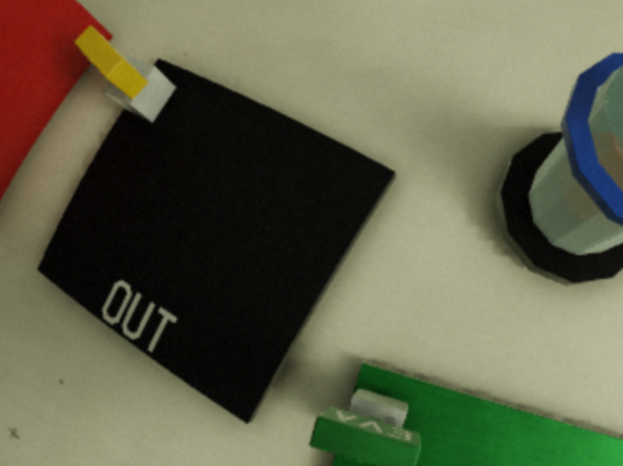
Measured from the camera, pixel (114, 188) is 25.0 cm away.
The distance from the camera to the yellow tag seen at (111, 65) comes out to 20.1 cm.
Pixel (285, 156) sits 23.3 cm from the camera.
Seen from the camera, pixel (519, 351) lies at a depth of 20.1 cm.
